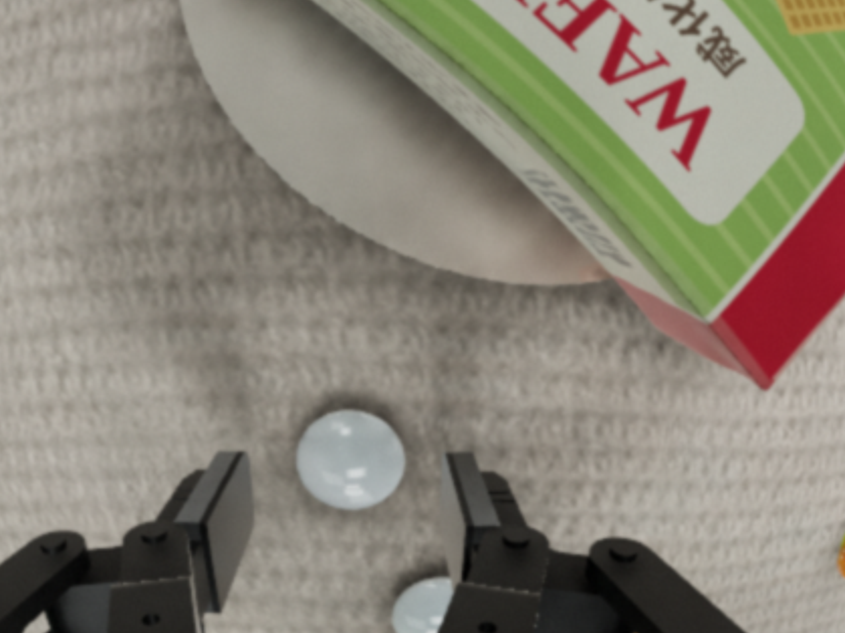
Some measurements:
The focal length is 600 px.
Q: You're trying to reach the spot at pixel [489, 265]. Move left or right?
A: right
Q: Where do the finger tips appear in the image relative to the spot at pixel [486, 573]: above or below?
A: above
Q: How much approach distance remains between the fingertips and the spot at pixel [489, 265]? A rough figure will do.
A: 1 inch
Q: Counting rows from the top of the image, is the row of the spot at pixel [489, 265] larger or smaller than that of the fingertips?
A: smaller
